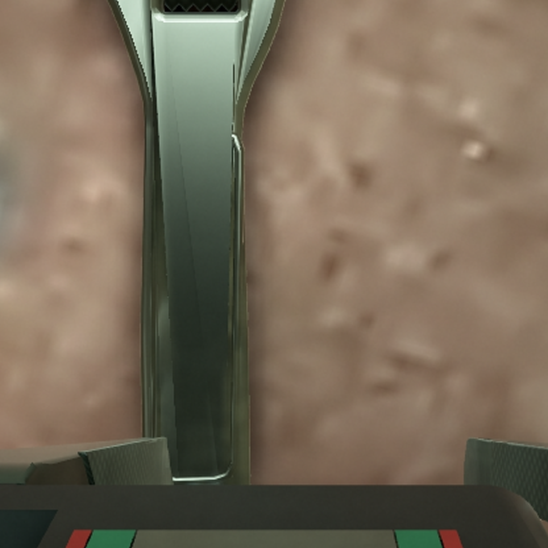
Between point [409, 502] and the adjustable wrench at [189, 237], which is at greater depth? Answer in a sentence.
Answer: Of point [409, 502] and the adjustable wrench at [189, 237], the one with the larger depth is the adjustable wrench at [189, 237].
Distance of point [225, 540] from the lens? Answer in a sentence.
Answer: In camera coordinates, point [225, 540] has a depth of 7.4 cm.
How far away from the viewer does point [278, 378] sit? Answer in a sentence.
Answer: From the lens, point [278, 378] is about 19.1 cm away.
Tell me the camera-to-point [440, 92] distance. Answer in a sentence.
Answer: Relative to the camera, point [440, 92] sits at a depth of 17.7 cm.
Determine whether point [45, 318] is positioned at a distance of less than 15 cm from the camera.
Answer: No.
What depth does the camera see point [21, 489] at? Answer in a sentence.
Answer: Point [21, 489] lies at roughly 8.5 cm from the camera.
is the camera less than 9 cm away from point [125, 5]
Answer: No.
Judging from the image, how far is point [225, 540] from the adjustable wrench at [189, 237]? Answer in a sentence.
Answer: The estimated distance from the adjustable wrench at [189, 237] to point [225, 540] is 10.4 cm.
